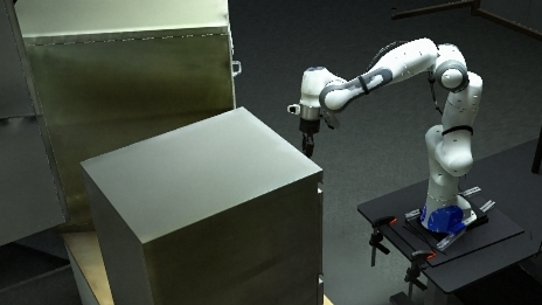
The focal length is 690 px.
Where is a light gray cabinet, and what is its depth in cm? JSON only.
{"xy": [221, 290], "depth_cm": 167.7}
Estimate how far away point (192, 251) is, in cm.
155.7
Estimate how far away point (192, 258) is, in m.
1.568
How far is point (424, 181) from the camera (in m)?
3.060
